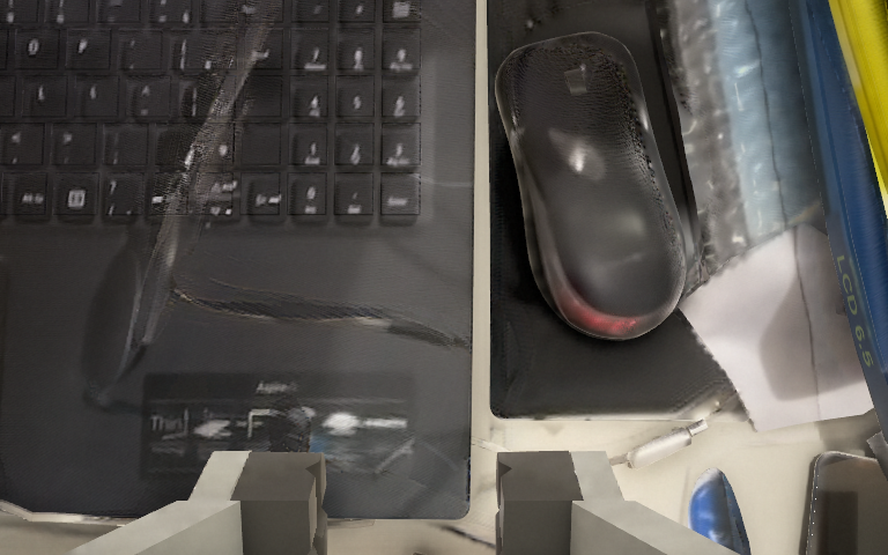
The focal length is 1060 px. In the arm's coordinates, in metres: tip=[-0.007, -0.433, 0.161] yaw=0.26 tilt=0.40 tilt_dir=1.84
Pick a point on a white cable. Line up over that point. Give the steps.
White cable: pixel (667, 441)
Going straight down, the gripper lands at: (434, 450)
Gap right in the picture ≈ 0.084 m
Gap up in the picture ≈ 0.004 m
Picture right, in the arm's axes = (cos(yaw), sin(yaw)) = (cos(0.26), sin(0.26)) = (0.966, 0.257)
Picture up, in the arm's axes = (-sin(yaw), cos(yaw)) = (-0.257, 0.966)
Move = gap right × picture right + gap up × picture up = 0.084 × (0.966, 0.257) + 0.004 × (-0.257, 0.966) = (0.080, 0.025) m
Goal = tip + move = (-0.007, -0.433) + (0.080, 0.025) = (0.073, -0.408) m
Distance to move = √(0.080² + 0.025²) = 0.084 m
Lined up to begin with (within 0.02 m)? 0.084 ≥ 0.02, so no
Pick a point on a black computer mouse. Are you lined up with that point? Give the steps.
Black computer mouse: pixel (590, 149)
Going straight down, the gripper lands at: (434, 450)
Gap right in the picture ≈ 0.055 m
Gap up in the picture ≈ 0.104 m
Picture right, in the arm's axes = (cos(yaw), sin(yaw)) = (cos(0.26), sin(0.26)) = (0.966, 0.257)
Picture up, in the arm's axes = (-sin(yaw), cos(yaw)) = (-0.257, 0.966)
Move = gap right × picture right + gap up × picture up = 0.055 × (0.966, 0.257) + 0.104 × (-0.257, 0.966) = (0.026, 0.115) m
Goal = tip + move = (-0.007, -0.433) + (0.026, 0.115) = (0.019, -0.318) m
Distance to move = √(0.026² + 0.115²) = 0.118 m
Lined up (within 0.02 m)? 0.118 ≥ 0.02, so no
